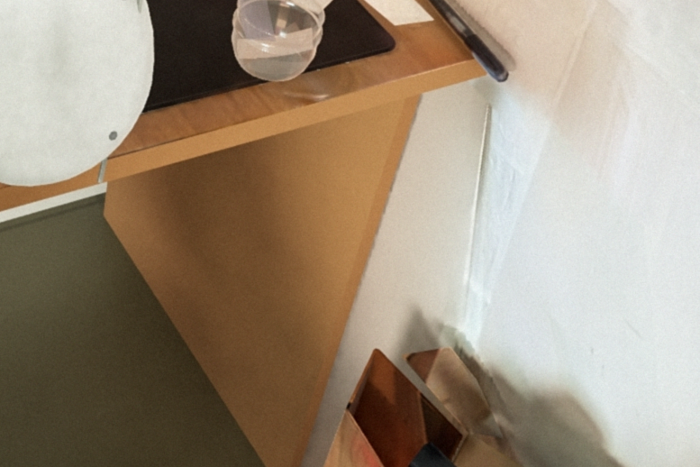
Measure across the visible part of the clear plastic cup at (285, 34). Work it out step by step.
Actual size ≈ 7.3 cm
Edge pixels: (232, 23), (319, 41)
Apparent size = √((319 - 232)² + (41 - 23)²) = 89 px
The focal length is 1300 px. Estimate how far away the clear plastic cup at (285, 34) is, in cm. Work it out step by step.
Distance = focal length × actual size / apparent size = 1300 × 7.3 / 89 = 106.6 cm
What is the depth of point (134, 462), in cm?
169.9
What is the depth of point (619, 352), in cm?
110.4
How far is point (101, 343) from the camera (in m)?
1.834
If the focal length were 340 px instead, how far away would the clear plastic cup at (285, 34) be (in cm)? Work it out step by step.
Distance = focal length × actual size / apparent size = 340 × 7.3 / 89 = 27.9 cm
